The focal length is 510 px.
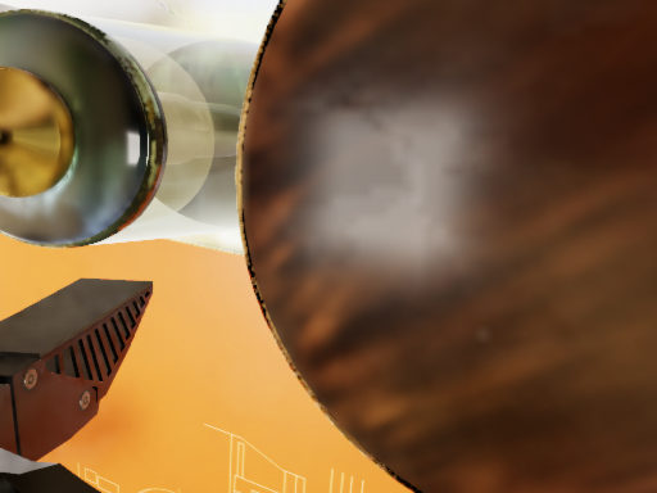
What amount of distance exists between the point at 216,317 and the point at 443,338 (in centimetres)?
26.8

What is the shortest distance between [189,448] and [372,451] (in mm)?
314

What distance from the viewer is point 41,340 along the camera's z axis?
0.131 metres

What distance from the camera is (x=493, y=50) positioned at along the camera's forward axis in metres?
0.064

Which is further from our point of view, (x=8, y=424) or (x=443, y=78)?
(x=8, y=424)

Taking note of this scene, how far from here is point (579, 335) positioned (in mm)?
66

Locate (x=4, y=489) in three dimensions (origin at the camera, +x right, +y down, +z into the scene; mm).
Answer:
(-9, 7, 14)

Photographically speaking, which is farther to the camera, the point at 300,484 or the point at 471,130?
the point at 300,484

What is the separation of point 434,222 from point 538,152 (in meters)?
0.016

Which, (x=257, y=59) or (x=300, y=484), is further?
(x=300, y=484)

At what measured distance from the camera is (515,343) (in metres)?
0.070

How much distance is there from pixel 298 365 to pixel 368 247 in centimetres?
2.5

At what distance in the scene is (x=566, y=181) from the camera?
6.4 centimetres

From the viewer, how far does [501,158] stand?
0.217ft

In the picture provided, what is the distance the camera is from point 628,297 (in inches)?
2.48

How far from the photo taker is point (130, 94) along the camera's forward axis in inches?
5.07

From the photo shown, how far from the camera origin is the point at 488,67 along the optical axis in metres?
0.065

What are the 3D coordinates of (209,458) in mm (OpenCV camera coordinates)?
(-82, 147, 351)

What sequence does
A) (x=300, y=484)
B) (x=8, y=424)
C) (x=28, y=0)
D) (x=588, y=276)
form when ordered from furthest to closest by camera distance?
(x=28, y=0)
(x=300, y=484)
(x=8, y=424)
(x=588, y=276)

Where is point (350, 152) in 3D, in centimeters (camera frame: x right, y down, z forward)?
(0.3, -1.4, 7.5)

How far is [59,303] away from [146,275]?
0.188 metres

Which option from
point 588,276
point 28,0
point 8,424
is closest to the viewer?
point 588,276

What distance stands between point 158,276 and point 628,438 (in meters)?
0.313
